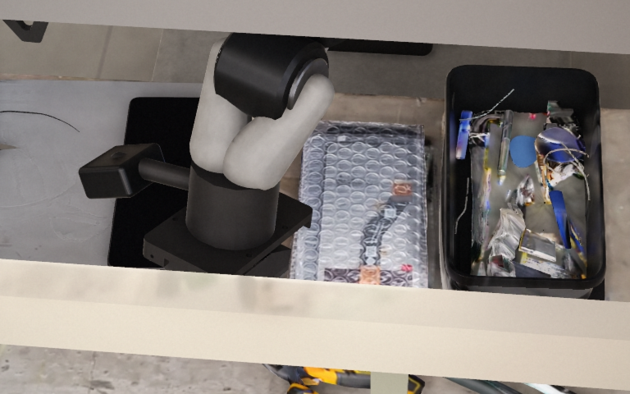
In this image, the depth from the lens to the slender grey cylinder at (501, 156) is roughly 114 cm.
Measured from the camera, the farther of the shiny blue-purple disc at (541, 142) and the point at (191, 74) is the point at (191, 74).
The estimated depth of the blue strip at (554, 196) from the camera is 112 cm.
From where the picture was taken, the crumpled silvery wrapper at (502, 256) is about 108 cm away.
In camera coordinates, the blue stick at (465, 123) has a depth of 117 cm.
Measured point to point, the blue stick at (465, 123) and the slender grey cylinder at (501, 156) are 4 cm apart.
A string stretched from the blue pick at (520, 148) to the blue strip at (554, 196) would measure 5 cm.
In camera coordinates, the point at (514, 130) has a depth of 117 cm.
